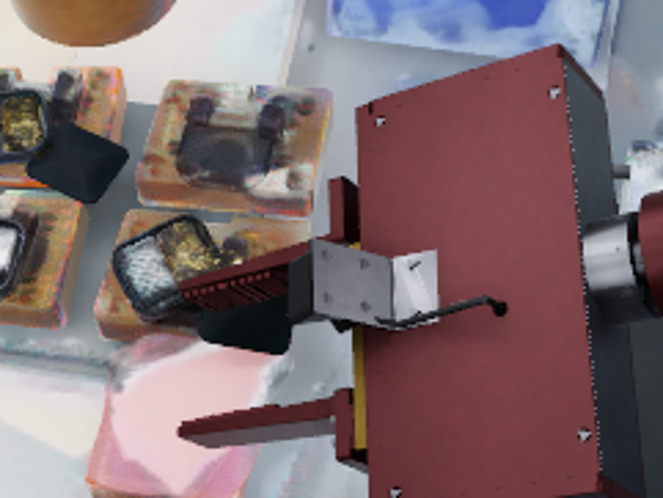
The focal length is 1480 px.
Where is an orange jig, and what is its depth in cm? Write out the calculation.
Location: (229, 138)
Opposite edges: (146, 140), (327, 154)
Apparent size = sqrt((327 - 146)^2 + (154 - 140)^2) = 182 px
True size: about 8.8 cm
Depth = focal length * true size / apparent size = 1480 * 8.8 / 182 = 71.6 cm
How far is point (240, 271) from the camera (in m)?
0.57
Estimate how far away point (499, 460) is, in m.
0.48
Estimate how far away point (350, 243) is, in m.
0.55
